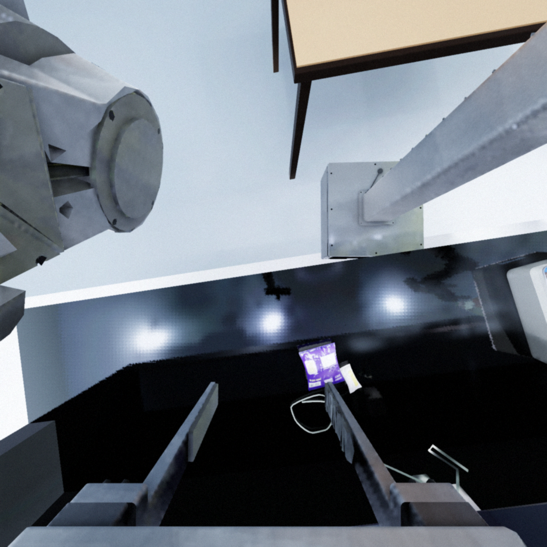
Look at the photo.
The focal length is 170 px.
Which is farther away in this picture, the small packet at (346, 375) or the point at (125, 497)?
the small packet at (346, 375)
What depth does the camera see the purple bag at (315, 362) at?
roughly 53.1 centimeters
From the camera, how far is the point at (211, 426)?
roughly 57.8 centimeters
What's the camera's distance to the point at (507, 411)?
roughly 55.0 centimeters
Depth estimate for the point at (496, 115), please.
roughly 35.3 centimeters
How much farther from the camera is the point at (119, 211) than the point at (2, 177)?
roughly 5.2 centimeters
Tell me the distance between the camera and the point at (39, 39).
roughly 6.7 centimeters
